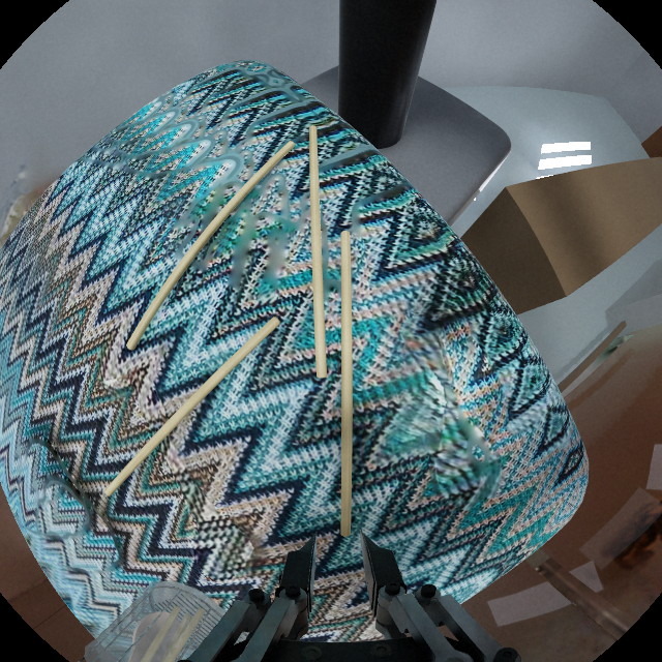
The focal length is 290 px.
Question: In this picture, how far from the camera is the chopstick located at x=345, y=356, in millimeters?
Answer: 169

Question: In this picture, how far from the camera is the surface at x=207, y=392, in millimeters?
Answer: 167

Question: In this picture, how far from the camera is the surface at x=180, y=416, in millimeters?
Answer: 163

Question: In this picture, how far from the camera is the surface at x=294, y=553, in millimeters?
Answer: 104

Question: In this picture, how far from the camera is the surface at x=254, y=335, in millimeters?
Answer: 171

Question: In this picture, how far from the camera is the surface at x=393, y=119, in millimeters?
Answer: 394

